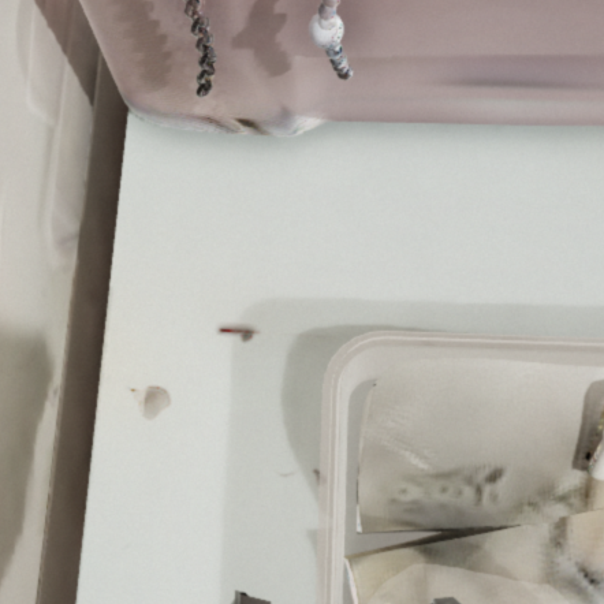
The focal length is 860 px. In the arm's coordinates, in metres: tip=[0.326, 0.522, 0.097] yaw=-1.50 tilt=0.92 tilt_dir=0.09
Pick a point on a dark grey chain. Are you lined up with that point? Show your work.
Dark grey chain: pixel (208, 73)
Where the gripper would land if lowered straight down: (328, 558)
Error right in the picture: about -0.025 m
Error up in the picture: about 0.103 m
Picture right, in the arm's axes = (cos(yaw), sin(yaw)) = (cos(-1.50), sin(-1.50)) = (0.071, -0.997)
Picture up, in the arm's axes = (-sin(yaw), cos(yaw)) = (0.997, 0.071)
Move = error right * picture right + error up * picture up = -0.025 * (0.071, -0.997) + 0.103 * (0.997, 0.071) = (0.101, 0.032) m
Target = tip + move = (0.326, 0.522) + (0.101, 0.032) = (0.427, 0.554) m
Distance to move = sqrt(0.101^2 + 0.032^2) = 0.106 m
Lined up (within 0.02 m)? 0.106 >= 0.02, so no
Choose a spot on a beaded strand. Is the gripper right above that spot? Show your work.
Beaded strand: pixel (330, 29)
Where the gripper would land if lowered straight down: (328, 558)
Error right in the picture: about 0.001 m
Error up in the picture: about 0.099 m
Picture right, in the arm's axes = (cos(yaw), sin(yaw)) = (cos(-1.50), sin(-1.50)) = (0.071, -0.997)
Picture up, in the arm's axes = (-sin(yaw), cos(yaw)) = (0.997, 0.071)
Move = error right * picture right + error up * picture up = 0.001 * (0.071, -0.997) + 0.099 * (0.997, 0.071) = (0.099, 0.006) m
Target = tip + move = (0.326, 0.522) + (0.099, 0.006) = (0.425, 0.528) m
Distance to move = sqrt(0.099^2 + 0.006^2) = 0.099 m
Lined up (within 0.02 m)? 0.099 >= 0.02, so no
